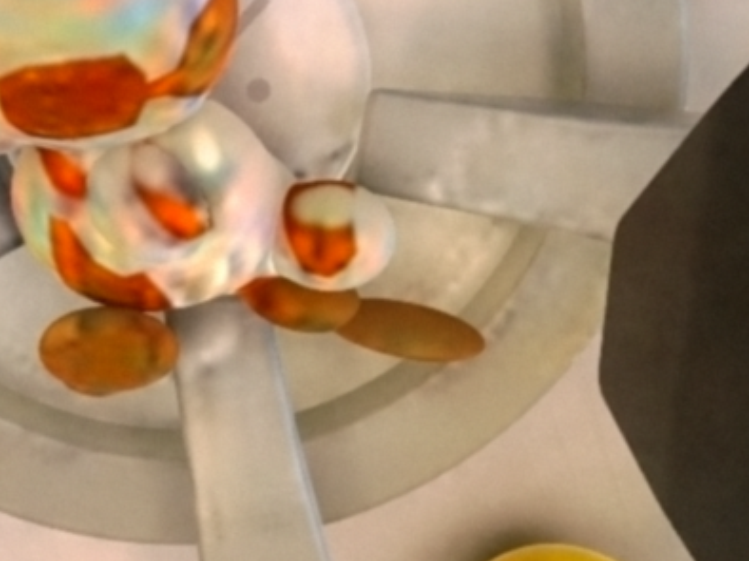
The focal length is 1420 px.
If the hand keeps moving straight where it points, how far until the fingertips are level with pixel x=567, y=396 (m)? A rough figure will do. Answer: Approximately 0.10 metres.
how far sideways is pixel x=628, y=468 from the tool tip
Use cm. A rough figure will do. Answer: Just about 7 centimetres to the right.
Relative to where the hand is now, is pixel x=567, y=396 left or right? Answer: Should be right.
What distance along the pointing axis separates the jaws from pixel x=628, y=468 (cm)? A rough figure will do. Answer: 10 centimetres or so.
